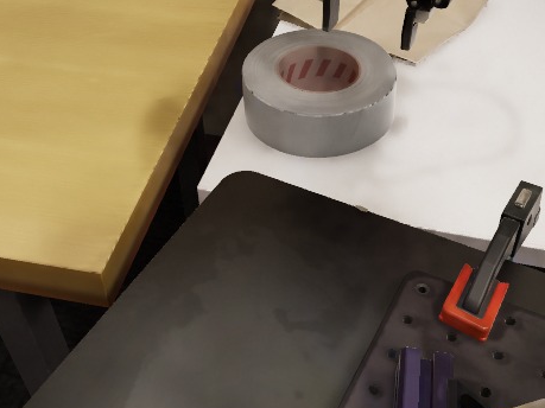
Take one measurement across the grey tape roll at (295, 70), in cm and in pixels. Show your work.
Real span ≈ 13.8 cm
Edge pixels: (243, 93), (395, 93)
Span in the image = 395 − 243 = 152 px
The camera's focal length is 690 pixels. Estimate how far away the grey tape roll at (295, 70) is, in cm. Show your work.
Depth = focal length × real span / span in the image = 690 × 13.8 / 152 = 62.6 cm
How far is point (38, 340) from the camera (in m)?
0.842
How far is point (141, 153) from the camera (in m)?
0.610
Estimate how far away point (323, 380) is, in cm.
38.3
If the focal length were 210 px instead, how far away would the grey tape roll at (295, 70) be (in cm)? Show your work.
Depth = focal length × real span / span in the image = 210 × 13.8 / 152 = 19.1 cm
